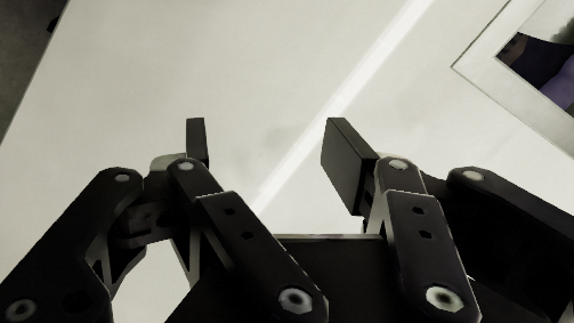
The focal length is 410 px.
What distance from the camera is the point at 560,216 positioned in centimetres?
11.9

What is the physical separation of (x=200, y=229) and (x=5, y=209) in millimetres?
208

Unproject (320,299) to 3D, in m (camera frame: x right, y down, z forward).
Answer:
(0.004, 0.023, 0.076)

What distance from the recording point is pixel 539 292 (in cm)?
12.4

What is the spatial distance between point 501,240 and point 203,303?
0.090 m

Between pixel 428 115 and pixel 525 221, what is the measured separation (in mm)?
168

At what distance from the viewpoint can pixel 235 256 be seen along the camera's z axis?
3.22 inches

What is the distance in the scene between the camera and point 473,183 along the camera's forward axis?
129 mm

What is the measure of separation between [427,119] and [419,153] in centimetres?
2.4

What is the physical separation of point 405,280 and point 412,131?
0.683 ft

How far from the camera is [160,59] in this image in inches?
8.46

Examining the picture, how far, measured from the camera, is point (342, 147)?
155mm

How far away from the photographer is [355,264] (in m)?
0.096

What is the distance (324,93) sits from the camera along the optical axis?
25.2 centimetres

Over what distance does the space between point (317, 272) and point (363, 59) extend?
0.592ft

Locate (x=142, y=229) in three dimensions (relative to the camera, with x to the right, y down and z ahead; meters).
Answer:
(-0.043, 0.020, 0.115)

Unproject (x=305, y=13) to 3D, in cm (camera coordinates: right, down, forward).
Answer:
(0.7, -8.1, 22.6)

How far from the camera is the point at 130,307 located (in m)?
0.294
